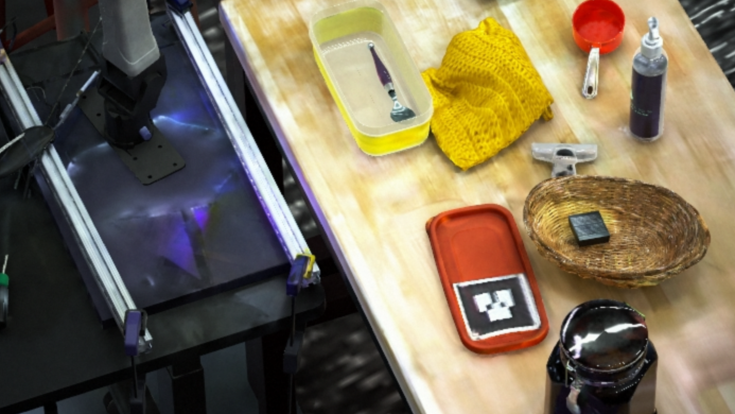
[request] Along the viewing direction, how far away is the yellow clear plastic container at [346, 52]?
[reply] 4.55 metres
[request] Order pixel [23, 39] and the red tray at [480, 309] by distance to the camera: which is closest?
[reply] the red tray at [480, 309]
[request] the yellow cloth at [466, 124] further than 2 metres from cam
Return a boolean.
[reply] true
[request] How far is pixel [51, 75] from where the picture was taken?
[reply] 4.68 metres
[request] Work out how far the brown wicker basket at [682, 249] is from the camera's viewpoint.
[reply] 4.24 metres
[request] What's the depth to pixel [547, 377]?
[reply] 4.04 metres
